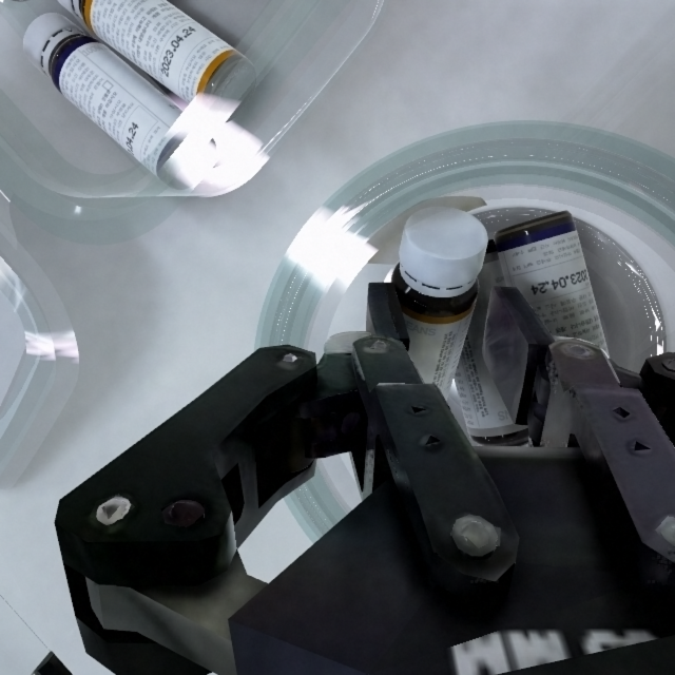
How far off is the white bottle at column 142, row 115 from whoever took this picture? Roughly is fine.
~8 inches
Give the depth of the spot at pixel column 50, row 470 relative to the camera. Roughly is fine.
~11 inches
Which is closer to where the photo was taken from, the spot at pixel column 513, row 542 or the spot at pixel column 512, row 267?
the spot at pixel column 513, row 542
Say how far the spot at pixel column 513, row 542 is from the white bottle at column 142, row 115. Roughly is fine.
~8 inches
which of the spot at pixel column 393, row 516 and the spot at pixel column 513, row 3 does the camera see from farther away
the spot at pixel column 513, row 3
Determine the distance from the spot at pixel column 438, row 575 to the spot at pixel column 513, row 3. Roughly is fine.
~7 inches
